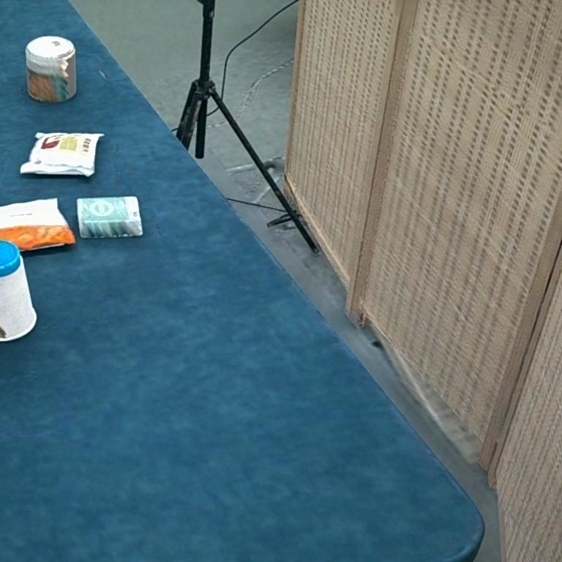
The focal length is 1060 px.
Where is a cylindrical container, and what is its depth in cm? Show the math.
Pixel: (49, 80)
Edge pixels: (27, 73), (75, 73)
Apparent size = 75 - 27 = 48 px
Real size ~ 7.1 cm
Distance = focal length * real size / apparent size = 1060 * 7.1 / 48 = 156.8 cm
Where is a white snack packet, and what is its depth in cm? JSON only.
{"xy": [74, 150], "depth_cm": 140.9}
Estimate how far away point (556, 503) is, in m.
1.499
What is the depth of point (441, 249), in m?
1.993
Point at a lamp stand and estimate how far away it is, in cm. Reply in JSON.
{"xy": [194, 105], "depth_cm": 223.4}
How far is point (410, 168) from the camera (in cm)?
202.0
